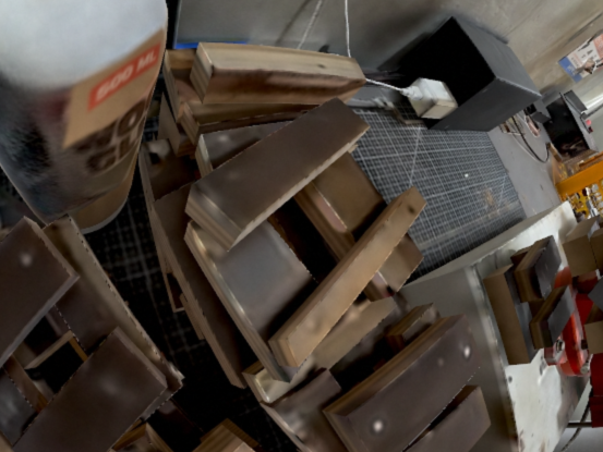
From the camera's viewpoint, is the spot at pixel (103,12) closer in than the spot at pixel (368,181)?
Yes.

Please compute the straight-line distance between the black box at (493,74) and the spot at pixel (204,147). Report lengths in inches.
Approx. 11.9 in.

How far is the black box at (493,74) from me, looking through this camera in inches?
Approx. 10.6 in.

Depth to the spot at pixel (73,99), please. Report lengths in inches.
Approx. 2.7 in.

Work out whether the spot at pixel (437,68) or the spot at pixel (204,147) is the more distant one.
The spot at pixel (437,68).

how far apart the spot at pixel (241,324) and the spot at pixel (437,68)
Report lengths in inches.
Approx. 13.9 in.

